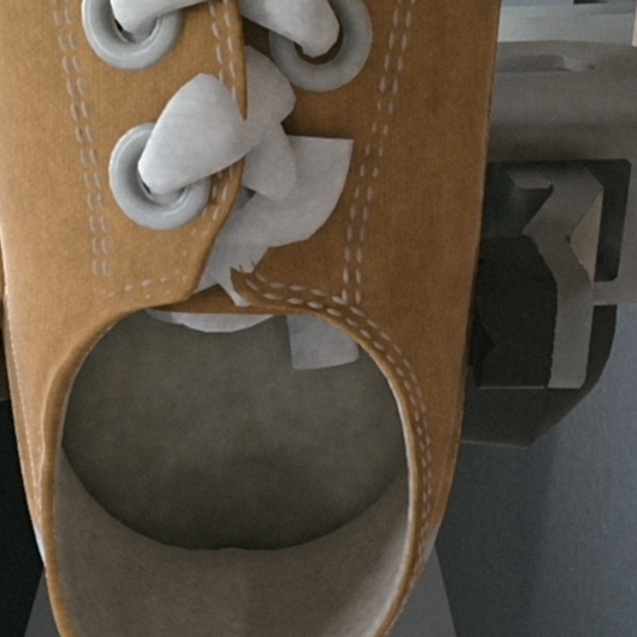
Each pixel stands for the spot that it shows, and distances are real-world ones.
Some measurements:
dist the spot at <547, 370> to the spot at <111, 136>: 7 cm
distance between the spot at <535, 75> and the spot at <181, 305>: 12 cm
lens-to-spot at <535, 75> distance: 22 cm
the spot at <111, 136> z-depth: 12 cm
